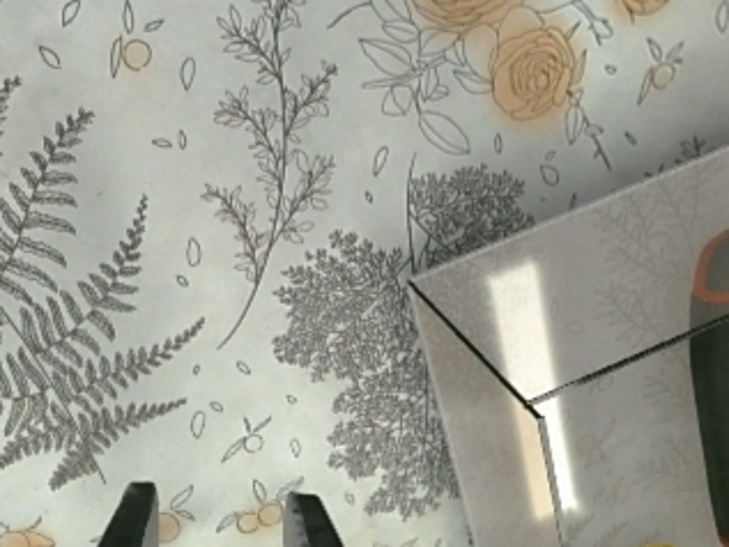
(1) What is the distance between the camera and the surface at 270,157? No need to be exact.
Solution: Estimated at 23 centimeters.
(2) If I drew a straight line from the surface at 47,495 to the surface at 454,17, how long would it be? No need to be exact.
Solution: About 19 centimeters apart.
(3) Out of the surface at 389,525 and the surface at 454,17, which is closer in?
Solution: The surface at 454,17 is in front.
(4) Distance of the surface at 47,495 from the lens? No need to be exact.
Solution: Somewhere near 25 centimeters.
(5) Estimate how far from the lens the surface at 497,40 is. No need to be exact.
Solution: About 24 centimeters from the camera.
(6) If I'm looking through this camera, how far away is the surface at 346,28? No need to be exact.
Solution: The camera is 22 centimeters from the surface at 346,28.
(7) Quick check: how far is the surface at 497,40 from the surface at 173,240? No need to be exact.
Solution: Close to 11 centimeters.
